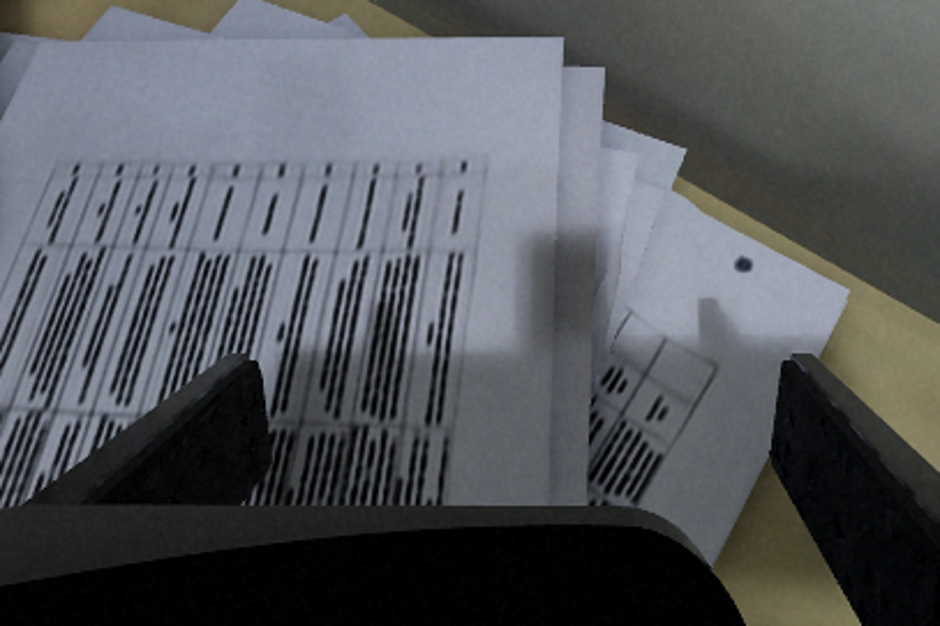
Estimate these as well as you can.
The printed sheet seen at (580,165): still ahead of the fingertips after they advance 20 cm in the direction they face? Write 1 for yes and 0 for no. 0
Vertical misalignment, gripper frame, to the printed sheet seen at (580,165): how much and which way? Report lengths in centimetres. Just the number. Use signs: + is down. -3.2
point (197,160) relative to the jaws, all three axes please
Report lengths in centimetres. Just the number. Count right and down and forward as positive. (-12.5, -3.4, 12.1)
How much should the end effector move right or left, up or down, and forward or back to get to point (280,460)? Report lengths in centimetres. Just the number. Count right and down and forward as positive. (-7.4, 4.6, 5.3)
